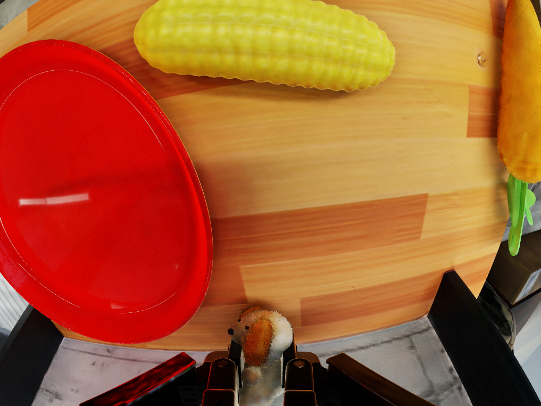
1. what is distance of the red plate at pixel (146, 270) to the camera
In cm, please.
13.1cm
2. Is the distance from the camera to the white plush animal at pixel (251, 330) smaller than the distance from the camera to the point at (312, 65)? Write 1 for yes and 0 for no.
0
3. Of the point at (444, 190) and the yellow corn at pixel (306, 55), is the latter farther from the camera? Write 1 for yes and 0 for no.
0
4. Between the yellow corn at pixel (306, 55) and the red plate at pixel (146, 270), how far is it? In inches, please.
5.1in
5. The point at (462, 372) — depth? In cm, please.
11.5cm
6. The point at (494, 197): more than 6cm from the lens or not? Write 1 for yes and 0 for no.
1
